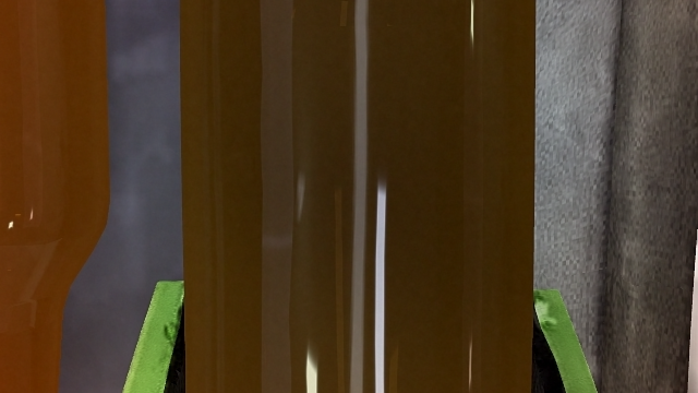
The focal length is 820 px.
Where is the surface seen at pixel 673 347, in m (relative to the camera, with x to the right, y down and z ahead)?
(0.070, 0.032, 0.175)

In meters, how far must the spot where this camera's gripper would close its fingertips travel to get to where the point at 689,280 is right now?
0.076

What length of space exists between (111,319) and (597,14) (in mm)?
139

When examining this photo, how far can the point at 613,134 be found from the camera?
8.01 inches

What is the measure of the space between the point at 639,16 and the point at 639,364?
8.2 cm

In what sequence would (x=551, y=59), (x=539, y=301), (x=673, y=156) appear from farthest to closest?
(x=551, y=59), (x=673, y=156), (x=539, y=301)

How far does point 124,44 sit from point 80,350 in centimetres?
7.3

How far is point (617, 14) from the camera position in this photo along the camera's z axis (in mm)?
202

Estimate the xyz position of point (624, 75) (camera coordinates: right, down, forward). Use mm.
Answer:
(67, -30, 200)

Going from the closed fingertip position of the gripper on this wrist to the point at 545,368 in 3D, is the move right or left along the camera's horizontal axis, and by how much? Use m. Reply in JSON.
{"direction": "right", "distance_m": 0.026}

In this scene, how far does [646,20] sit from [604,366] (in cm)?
8.5

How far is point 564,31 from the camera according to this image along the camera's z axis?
0.656ft

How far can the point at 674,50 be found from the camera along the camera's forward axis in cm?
17.9

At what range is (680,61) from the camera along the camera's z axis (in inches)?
6.97

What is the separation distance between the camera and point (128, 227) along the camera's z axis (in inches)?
7.68

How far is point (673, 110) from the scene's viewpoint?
180 mm

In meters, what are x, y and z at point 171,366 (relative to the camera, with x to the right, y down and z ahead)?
(-0.025, 0.024, 0.117)

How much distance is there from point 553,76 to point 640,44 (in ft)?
0.070

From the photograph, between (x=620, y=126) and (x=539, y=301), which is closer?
(x=539, y=301)

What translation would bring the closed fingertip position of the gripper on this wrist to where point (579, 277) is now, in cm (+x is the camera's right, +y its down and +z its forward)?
(5.6, -0.2, 6.0)

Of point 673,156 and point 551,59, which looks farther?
point 551,59

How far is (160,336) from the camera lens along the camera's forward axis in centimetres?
12.3

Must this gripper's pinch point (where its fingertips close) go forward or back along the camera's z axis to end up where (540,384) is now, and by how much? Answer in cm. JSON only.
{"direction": "back", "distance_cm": 2.9}

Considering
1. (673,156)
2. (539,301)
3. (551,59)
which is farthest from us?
(551,59)

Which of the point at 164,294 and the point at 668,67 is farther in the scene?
the point at 668,67

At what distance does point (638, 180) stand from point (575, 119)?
2.2 centimetres

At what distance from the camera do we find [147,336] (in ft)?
0.404
